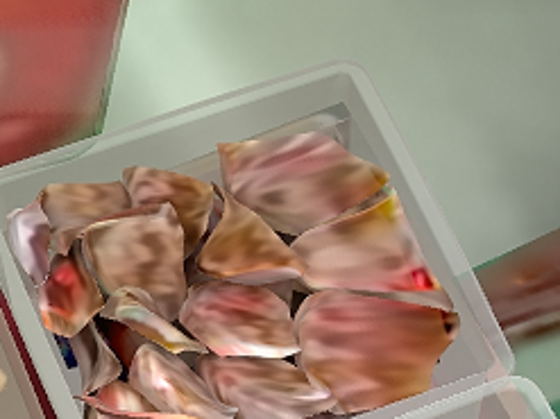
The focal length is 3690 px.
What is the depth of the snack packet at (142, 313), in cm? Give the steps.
Actual size ≈ 7.2 cm
Endpoints: (108, 296), (201, 343)
Size in pixels = sqrt((201 - 108)^2 + (343 - 296)^2) = 104 px
Distance = focal length * actual size / size in pixels = 3690 * 7.2 / 104 = 255.5 cm
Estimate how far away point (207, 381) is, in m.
2.548
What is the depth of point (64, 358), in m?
2.667
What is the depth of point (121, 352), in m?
2.597
